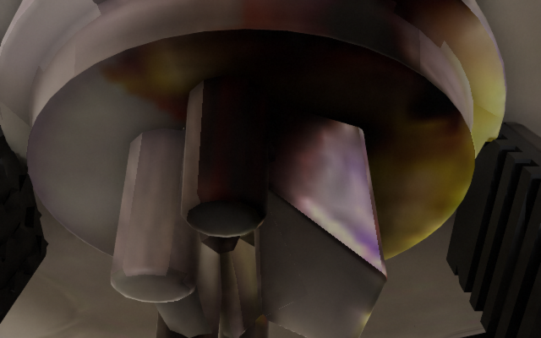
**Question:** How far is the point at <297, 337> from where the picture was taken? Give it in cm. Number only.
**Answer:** 15.7

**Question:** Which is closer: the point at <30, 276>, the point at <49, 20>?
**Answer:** point at <49, 20>

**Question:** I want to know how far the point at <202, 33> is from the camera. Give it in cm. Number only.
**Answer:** 4.2

